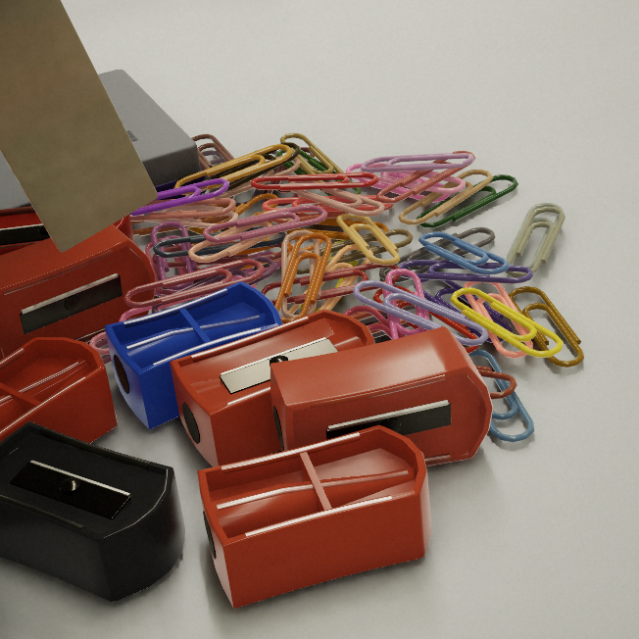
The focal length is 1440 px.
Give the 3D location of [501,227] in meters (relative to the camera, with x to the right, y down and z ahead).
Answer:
(0.040, -0.020, 0.320)

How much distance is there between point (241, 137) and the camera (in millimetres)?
372

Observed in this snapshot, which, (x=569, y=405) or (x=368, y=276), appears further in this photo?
(x=368, y=276)

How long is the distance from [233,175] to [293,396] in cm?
10.7

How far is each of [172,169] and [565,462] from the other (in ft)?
0.44

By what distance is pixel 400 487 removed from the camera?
23.2 centimetres

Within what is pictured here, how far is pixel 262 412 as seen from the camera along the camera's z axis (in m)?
0.25

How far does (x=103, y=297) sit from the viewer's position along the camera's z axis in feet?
0.97

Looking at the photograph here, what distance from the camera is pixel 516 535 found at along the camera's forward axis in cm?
23.5

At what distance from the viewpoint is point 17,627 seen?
9.00 inches

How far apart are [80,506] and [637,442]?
96mm

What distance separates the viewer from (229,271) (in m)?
0.29

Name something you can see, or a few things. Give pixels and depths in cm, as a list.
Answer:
- blue paper clip [519, 407]: 26.0 cm
- black sharpener [108, 539]: 22.3 cm
- red sharpener [314, 541]: 22.4 cm
- brown paper clip [573, 336]: 27.8 cm

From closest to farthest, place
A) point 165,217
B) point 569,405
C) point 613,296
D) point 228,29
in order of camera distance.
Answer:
point 569,405 → point 613,296 → point 165,217 → point 228,29

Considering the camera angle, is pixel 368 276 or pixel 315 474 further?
pixel 368 276

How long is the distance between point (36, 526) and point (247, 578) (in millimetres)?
36

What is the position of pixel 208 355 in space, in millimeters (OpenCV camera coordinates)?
(-20, 7, 264)

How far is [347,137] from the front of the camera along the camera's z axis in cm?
36.6
